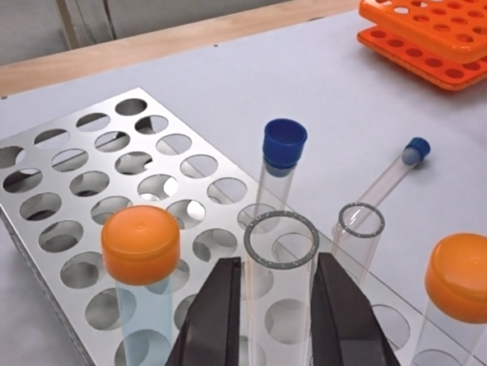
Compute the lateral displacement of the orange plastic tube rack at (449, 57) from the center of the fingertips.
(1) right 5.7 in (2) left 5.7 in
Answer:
(1)
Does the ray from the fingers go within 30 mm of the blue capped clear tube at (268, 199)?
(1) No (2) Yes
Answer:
(1)
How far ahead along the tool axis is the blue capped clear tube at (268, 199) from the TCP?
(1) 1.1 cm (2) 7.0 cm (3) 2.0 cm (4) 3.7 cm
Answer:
(2)
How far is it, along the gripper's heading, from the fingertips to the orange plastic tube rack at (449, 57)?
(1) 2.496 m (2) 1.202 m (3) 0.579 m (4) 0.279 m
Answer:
(4)
